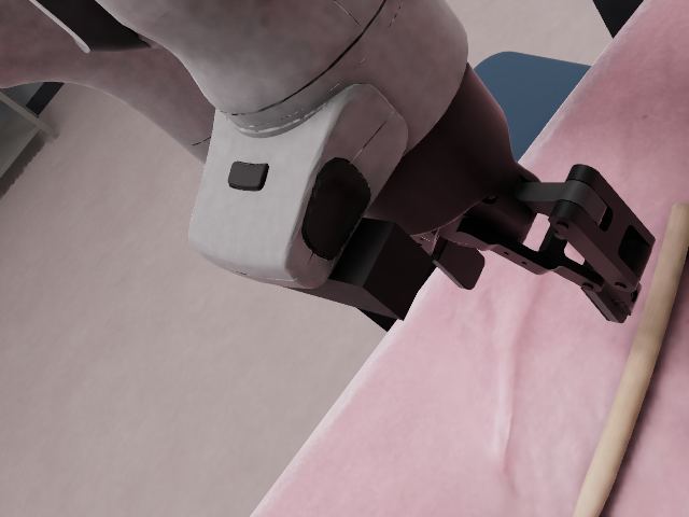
Out of the wooden stick at pixel (628, 406) and the spot at pixel (342, 112), which one is the farther away?
(A) the spot at pixel (342, 112) (B) the wooden stick at pixel (628, 406)
B
Out of the spot at pixel (557, 261) and the spot at pixel (673, 368), which one is the farther away?
(A) the spot at pixel (557, 261) (B) the spot at pixel (673, 368)
B
Out of the spot at pixel (464, 227) and the spot at pixel (444, 414), which one is the farther away?
(A) the spot at pixel (464, 227) (B) the spot at pixel (444, 414)
B
